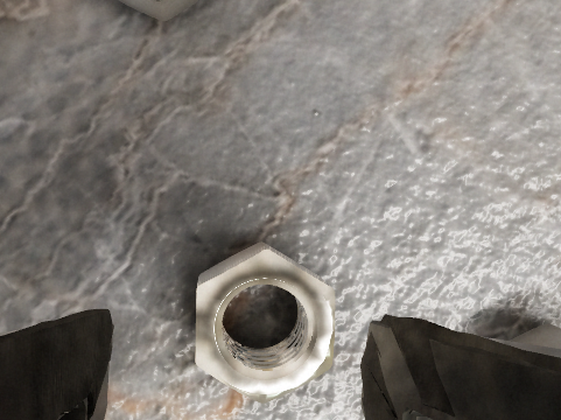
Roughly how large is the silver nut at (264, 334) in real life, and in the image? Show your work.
True size ≈ 2.7 cm
Edge pixels: (263, 403), (267, 245)
Apparent size = sqrt((267 - 263)^2 + (403 - 245)^2) = 158 px
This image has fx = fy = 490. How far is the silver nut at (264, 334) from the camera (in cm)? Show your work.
Distance from the camera = focal length * true size / apparent size = 490 * 2.7 / 158 = 8.4 cm
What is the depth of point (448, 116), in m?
0.09
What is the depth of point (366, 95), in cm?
9.3
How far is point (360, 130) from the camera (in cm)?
9.4
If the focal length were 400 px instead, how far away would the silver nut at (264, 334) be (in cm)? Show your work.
Distance from the camera = focal length * true size / apparent size = 400 * 2.7 / 158 = 6.8 cm
